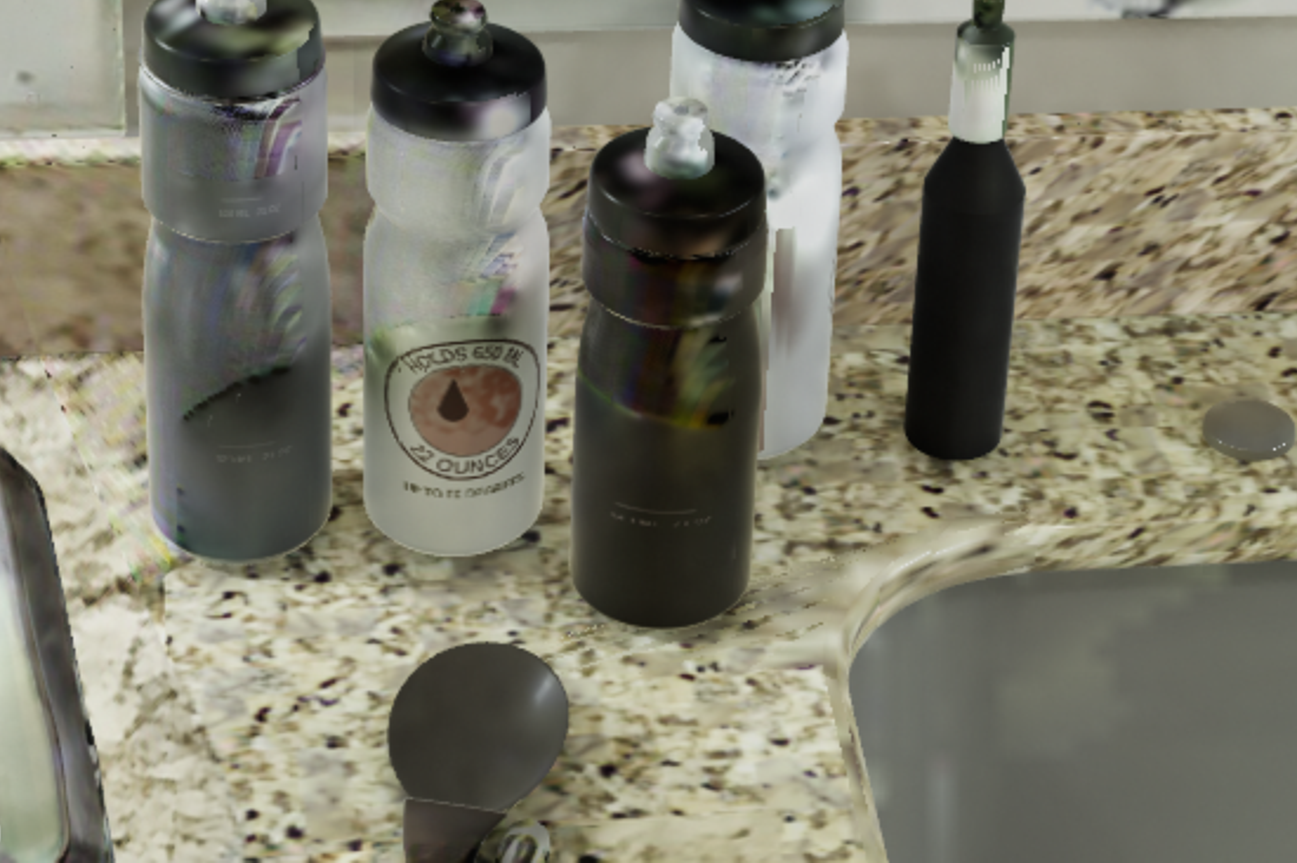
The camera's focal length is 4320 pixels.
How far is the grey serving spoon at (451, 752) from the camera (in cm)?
160.7
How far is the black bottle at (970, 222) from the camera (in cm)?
178.6
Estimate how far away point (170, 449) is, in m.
1.702
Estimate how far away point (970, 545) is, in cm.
179.3
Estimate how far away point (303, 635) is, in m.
1.698
